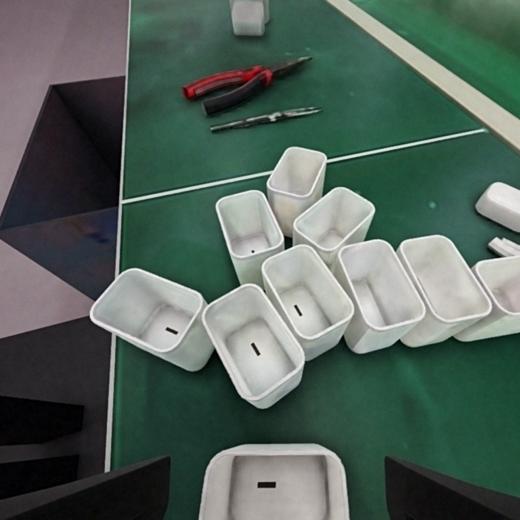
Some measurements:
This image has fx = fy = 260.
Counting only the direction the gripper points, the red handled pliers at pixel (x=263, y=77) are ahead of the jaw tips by seven inches.
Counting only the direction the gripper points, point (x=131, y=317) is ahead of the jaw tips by two inches.
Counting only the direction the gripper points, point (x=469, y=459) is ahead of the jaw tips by two inches.
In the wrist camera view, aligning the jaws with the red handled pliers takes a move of one inch left and twelve inches up.
